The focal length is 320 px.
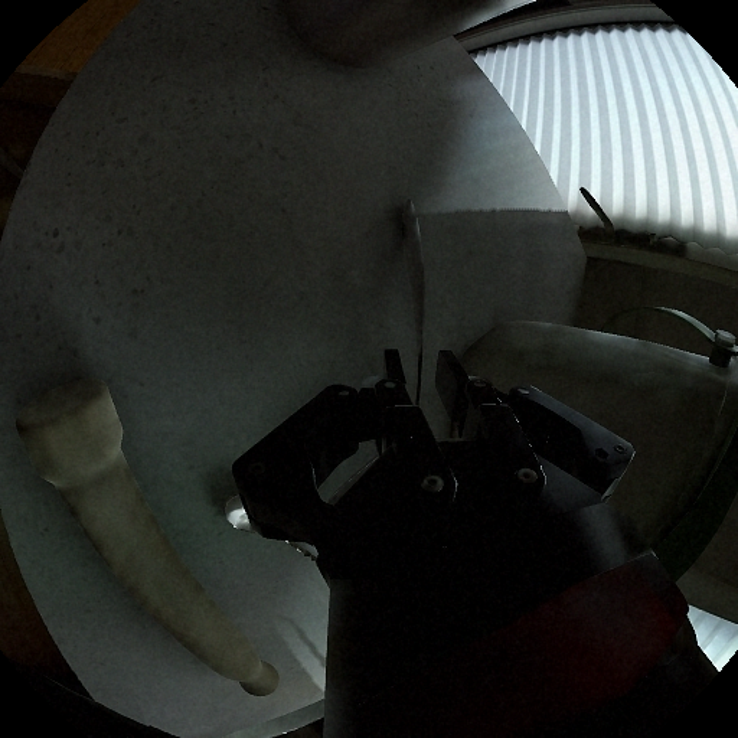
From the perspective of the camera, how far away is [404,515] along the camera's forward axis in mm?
70

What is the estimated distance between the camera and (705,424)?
96 millimetres

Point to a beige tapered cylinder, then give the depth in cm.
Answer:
[77,415], 6.6 cm

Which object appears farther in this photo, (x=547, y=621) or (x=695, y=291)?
(x=695, y=291)

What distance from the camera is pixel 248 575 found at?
6.64 inches

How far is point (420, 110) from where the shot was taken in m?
0.156

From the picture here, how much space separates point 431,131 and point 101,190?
7.47 inches

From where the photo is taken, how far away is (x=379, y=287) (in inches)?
6.94

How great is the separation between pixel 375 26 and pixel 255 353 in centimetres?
16.2

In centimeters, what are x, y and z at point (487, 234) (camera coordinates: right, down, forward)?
(9.7, -11.0, 23.2)

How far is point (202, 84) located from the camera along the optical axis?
83mm

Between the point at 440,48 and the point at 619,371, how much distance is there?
0.848ft

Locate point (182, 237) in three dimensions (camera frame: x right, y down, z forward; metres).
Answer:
(-0.074, -0.052, 0.104)

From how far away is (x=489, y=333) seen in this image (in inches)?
10.11

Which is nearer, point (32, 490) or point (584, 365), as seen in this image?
point (32, 490)

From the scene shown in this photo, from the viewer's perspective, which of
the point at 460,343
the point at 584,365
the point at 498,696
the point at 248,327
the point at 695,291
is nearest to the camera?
the point at 498,696

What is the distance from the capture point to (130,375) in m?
0.105

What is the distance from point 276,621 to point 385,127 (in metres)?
0.360
